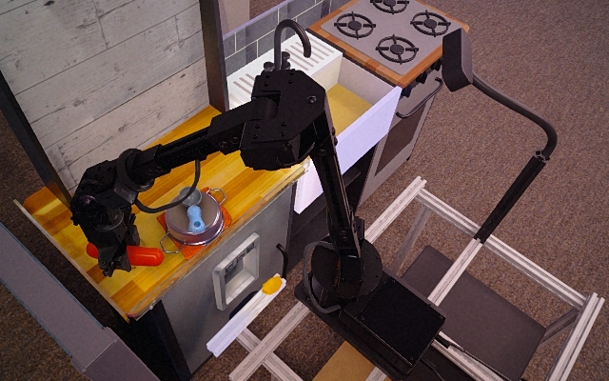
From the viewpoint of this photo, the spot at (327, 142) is 440mm away.
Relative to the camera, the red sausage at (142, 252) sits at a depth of 675mm.
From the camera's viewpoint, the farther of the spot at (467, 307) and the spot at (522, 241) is the spot at (522, 241).
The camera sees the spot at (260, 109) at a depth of 428mm.
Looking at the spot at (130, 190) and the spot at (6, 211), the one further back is the spot at (6, 211).
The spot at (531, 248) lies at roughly 1446mm from the camera.
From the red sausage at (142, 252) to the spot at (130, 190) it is 194mm.
